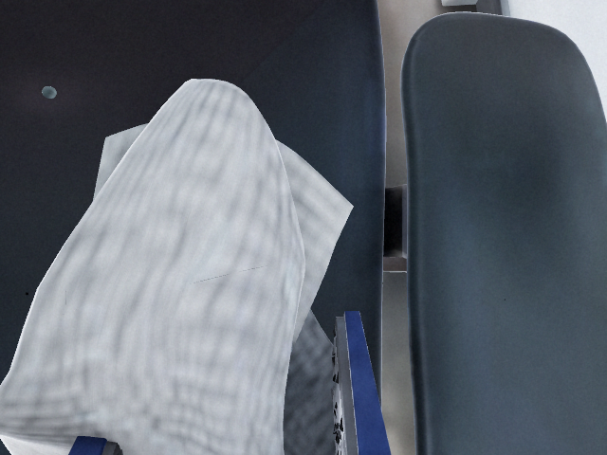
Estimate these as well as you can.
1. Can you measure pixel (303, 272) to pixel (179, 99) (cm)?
4.7
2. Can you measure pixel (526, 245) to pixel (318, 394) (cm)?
12.9
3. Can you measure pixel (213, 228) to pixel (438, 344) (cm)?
16.4
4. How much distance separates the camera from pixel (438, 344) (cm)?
26.9
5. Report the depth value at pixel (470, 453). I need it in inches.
10.3
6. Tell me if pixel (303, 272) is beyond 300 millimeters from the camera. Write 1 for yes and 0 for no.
0
